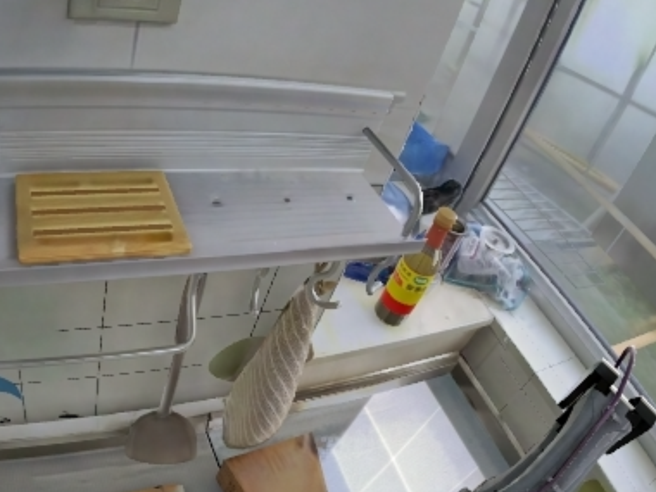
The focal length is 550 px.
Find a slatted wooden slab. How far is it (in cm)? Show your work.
Pixel: (69, 209)
Endpoints: (15, 219), (177, 211)
Apparent size = sqrt((177 - 15)^2 + (219 - 211)^2) = 162 px
Actual size ≈ 12.6 cm
Distance = focal length * actual size / apparent size = 550 * 12.6 / 162 = 42.8 cm
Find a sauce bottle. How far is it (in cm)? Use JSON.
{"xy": [394, 315], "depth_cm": 86.5}
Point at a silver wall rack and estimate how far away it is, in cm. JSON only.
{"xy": [270, 154], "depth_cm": 50.6}
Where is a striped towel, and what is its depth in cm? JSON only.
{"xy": [256, 403], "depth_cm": 66.6}
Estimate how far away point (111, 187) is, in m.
0.429
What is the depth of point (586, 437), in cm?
42.1
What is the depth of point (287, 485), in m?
0.723
